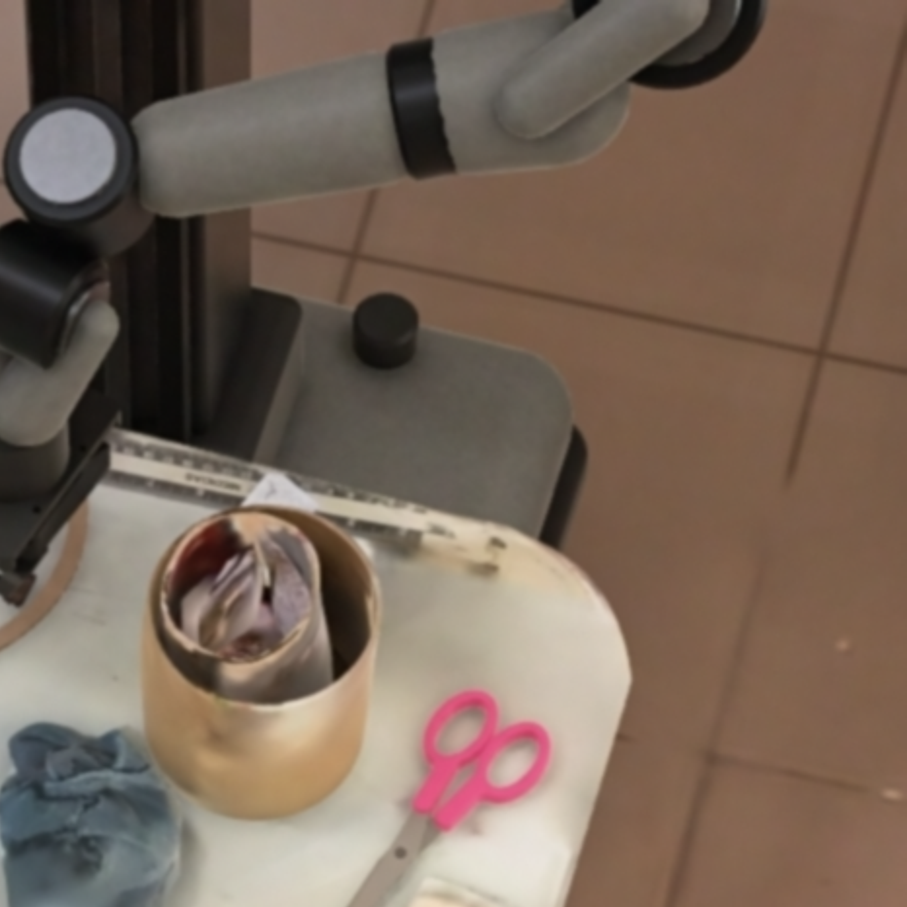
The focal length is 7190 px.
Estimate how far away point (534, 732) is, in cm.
346.2
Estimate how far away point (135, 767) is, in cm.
345.3
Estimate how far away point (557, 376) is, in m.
4.343
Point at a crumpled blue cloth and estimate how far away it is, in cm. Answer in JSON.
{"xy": [92, 872], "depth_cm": 341.3}
